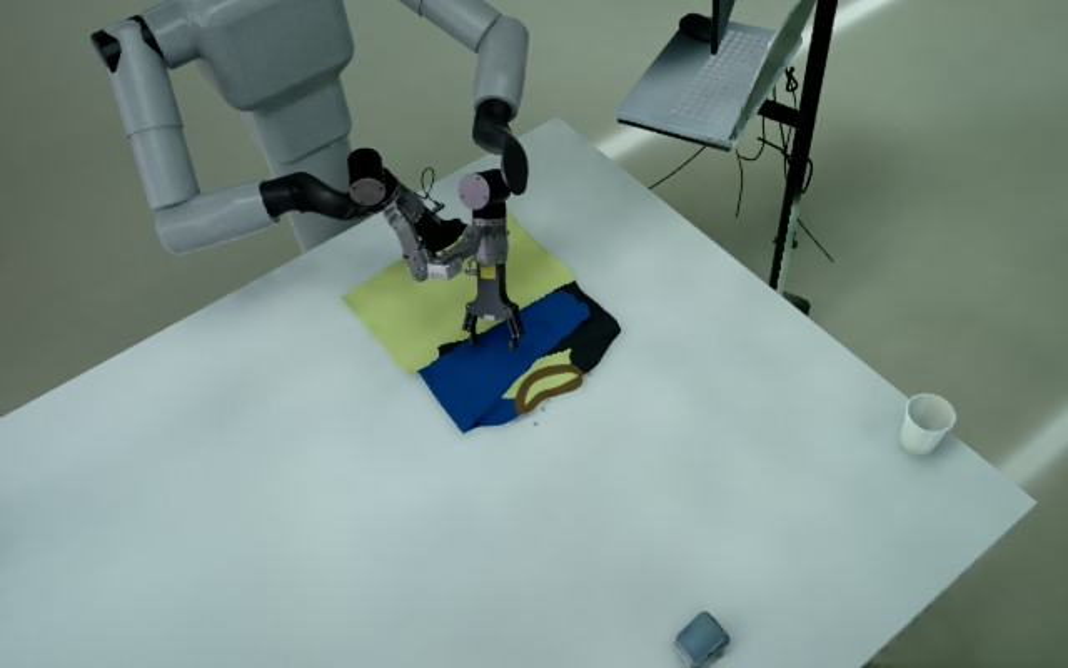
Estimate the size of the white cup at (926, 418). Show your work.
Real span ≈ 9.4 cm
Edges: (903, 445), (943, 399)
Apparent span = √((943 − 903)² + (445 − 399)²) = 61 px
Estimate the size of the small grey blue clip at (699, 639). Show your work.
Real span ≈ 7.0 cm
Edges: (680, 655), (719, 624)
Apparent span = √((719 − 680)² + (655 − 624)²) = 50 px
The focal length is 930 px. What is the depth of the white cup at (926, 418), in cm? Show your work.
Depth = focal length × real span / apparent span = 930 × 9.4 / 61 = 143.3 cm
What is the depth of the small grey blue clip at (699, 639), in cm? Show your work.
Depth = focal length × real span / apparent span = 930 × 7.0 / 50 = 130.2 cm
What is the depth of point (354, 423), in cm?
156.5
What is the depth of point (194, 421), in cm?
159.1
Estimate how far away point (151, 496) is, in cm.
150.7
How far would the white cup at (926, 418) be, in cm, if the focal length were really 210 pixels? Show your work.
Depth = focal length × real span / apparent span = 210 × 9.4 / 61 = 32.4 cm
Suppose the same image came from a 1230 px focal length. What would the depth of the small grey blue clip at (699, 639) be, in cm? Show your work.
Depth = focal length × real span / apparent span = 1230 × 7.0 / 50 = 172.2 cm
